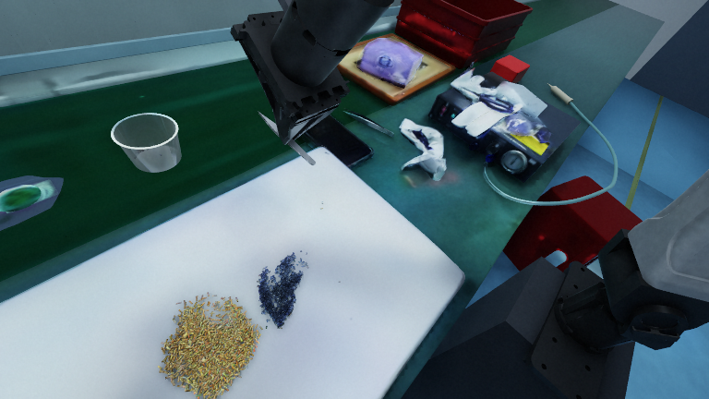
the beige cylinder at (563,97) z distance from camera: 80.1cm.
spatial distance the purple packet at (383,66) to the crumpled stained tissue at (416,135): 21.3cm.
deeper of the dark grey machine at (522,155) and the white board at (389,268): The dark grey machine.
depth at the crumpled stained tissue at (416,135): 54.9cm.
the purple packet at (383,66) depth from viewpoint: 64.8cm.
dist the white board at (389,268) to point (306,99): 21.1cm.
